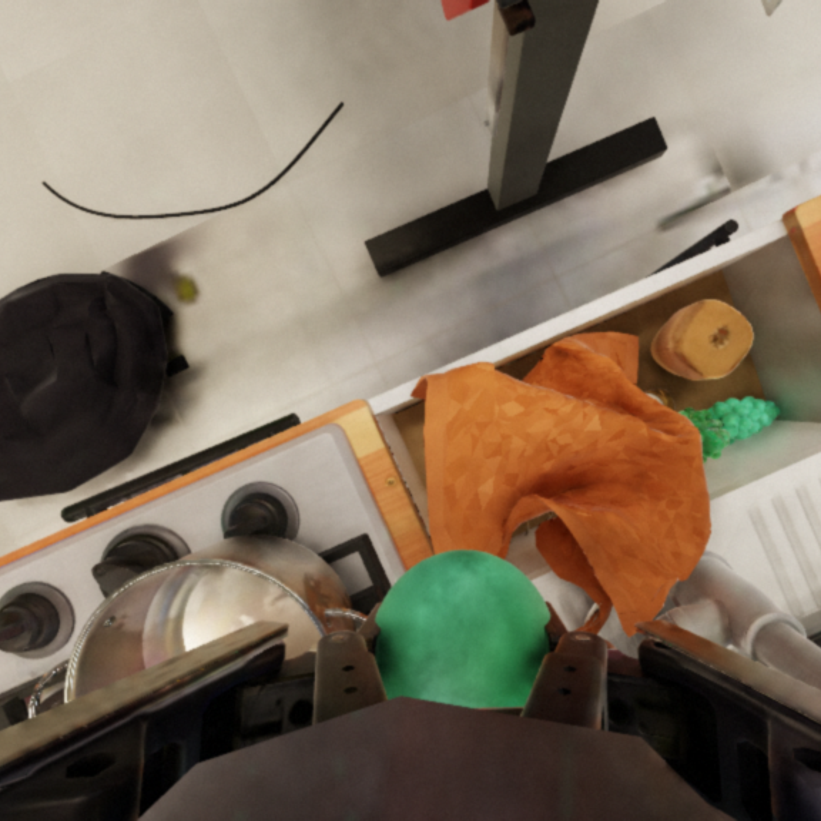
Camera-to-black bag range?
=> 74.0 cm
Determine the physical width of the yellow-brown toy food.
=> 6.2 cm
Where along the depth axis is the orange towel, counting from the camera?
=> 24.6 cm
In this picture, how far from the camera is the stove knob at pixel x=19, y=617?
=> 26.5 cm
